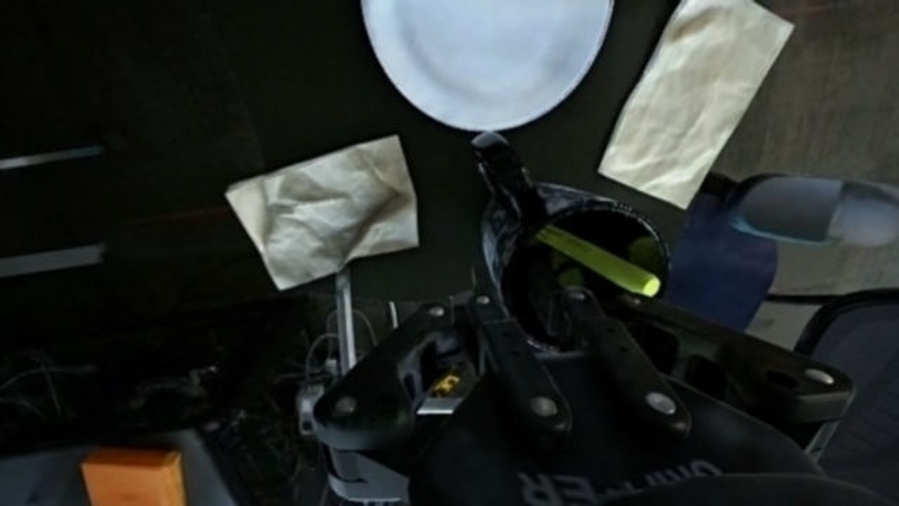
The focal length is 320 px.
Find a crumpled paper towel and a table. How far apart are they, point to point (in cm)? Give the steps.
Crumpled paper towel: at (305, 225), depth ≈ 29.5 cm
Table: at (344, 315), depth ≈ 28.4 cm
Offset across the image ≈ 9.1 cm
Depth offset = 29.5 − 28.4 = 1.1 cm
Total distance = √(offset across the image² + depth offset²) = √(9.1² + 1.1²) = 9.2 cm
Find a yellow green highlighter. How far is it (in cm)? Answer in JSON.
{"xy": [632, 281], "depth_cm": 16.7}
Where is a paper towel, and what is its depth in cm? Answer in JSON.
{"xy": [683, 87], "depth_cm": 27.7}
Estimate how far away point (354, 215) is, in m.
0.30
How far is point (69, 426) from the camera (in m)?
1.22
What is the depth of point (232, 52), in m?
0.26
